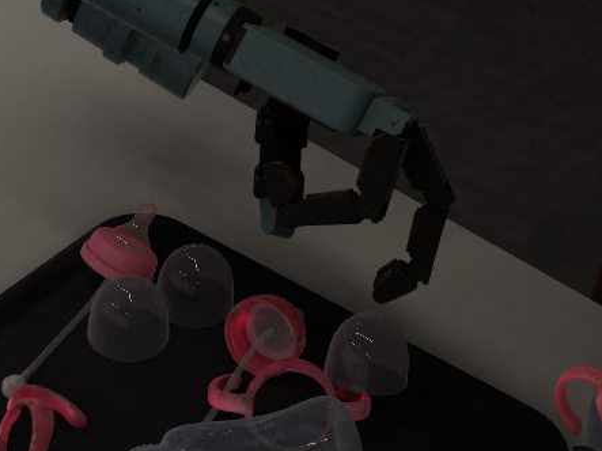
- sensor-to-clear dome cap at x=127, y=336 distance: 1.053 m.
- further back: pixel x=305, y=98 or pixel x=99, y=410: Pixel x=99, y=410.
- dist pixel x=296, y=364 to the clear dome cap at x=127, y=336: 0.134 m.
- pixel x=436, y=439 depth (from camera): 1.040 m.
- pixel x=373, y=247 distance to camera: 1.207 m.
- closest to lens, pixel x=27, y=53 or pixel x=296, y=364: Pixel x=296, y=364.
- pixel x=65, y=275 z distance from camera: 1.123 m.
